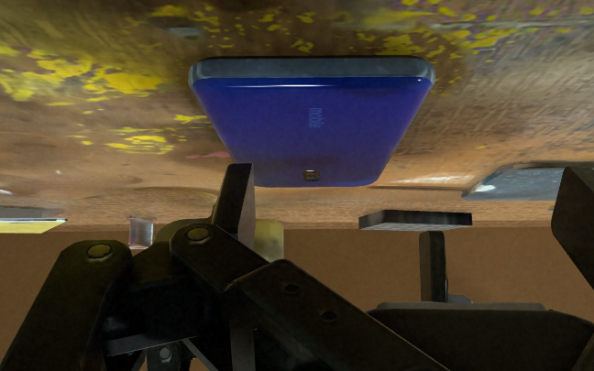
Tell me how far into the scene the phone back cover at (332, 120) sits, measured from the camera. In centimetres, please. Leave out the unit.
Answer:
20.1
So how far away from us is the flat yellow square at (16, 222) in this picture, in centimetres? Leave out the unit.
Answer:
45.8
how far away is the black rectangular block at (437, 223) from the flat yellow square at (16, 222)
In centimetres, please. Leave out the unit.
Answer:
36.4
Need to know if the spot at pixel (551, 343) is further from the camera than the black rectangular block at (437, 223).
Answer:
nope
